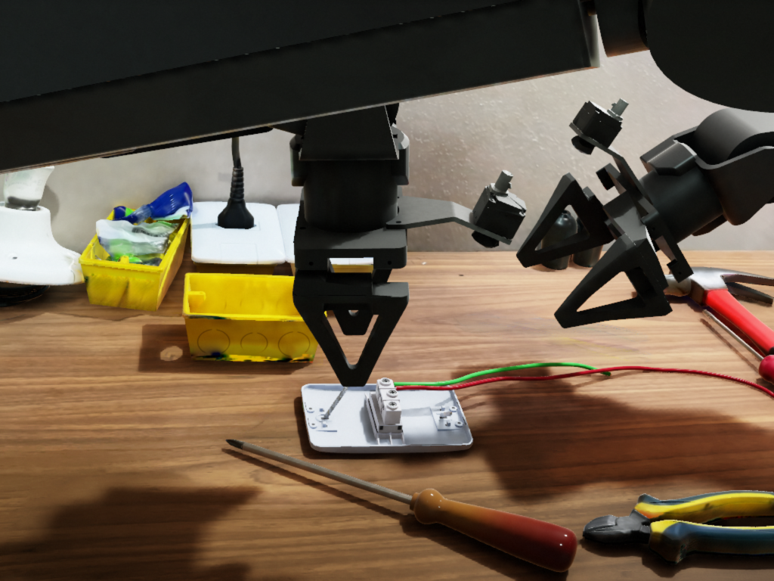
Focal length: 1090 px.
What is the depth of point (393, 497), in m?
0.734
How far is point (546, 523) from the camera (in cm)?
70.0
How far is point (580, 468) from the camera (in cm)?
80.4
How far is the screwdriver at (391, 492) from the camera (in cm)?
75.2
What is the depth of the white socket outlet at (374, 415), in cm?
83.8
